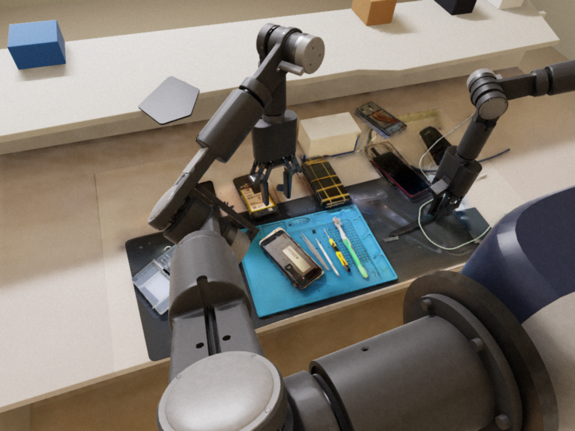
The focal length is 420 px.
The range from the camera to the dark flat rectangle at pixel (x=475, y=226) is 107.6 centimeters.
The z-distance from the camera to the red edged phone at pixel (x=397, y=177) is 116.1 centimeters.
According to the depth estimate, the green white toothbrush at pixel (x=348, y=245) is 100.4 centimeters from the camera.
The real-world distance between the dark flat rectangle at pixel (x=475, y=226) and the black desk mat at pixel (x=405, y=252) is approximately 21.1 centimeters.
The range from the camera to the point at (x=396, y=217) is 108.9 centimeters.
